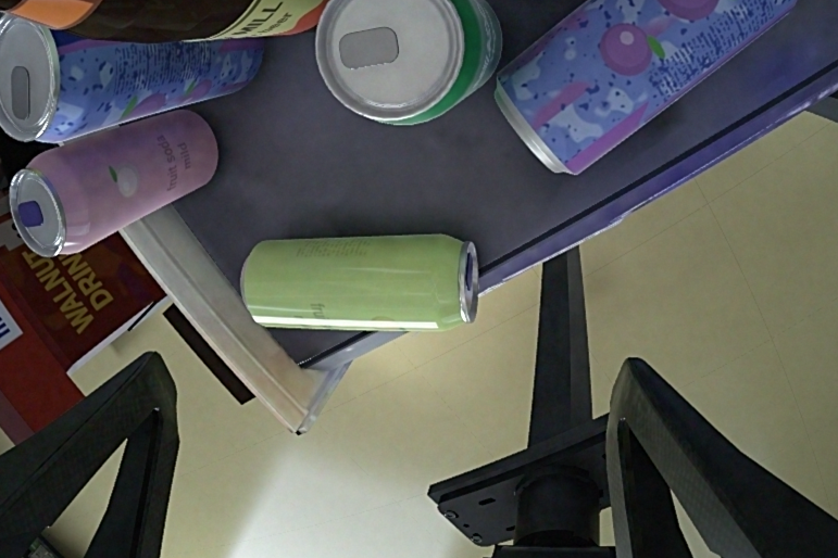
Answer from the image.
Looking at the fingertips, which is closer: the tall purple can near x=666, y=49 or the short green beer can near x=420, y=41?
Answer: The short green beer can.
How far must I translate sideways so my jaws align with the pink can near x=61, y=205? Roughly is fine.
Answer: Left by 7 in.
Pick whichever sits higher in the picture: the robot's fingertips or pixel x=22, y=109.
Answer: Pixel x=22, y=109.
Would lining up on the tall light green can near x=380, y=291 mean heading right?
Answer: No.
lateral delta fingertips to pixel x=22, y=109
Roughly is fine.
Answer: Left by 6 in.
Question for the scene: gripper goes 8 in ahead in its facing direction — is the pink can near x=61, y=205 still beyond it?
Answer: No.
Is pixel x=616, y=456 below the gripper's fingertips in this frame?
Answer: Yes.
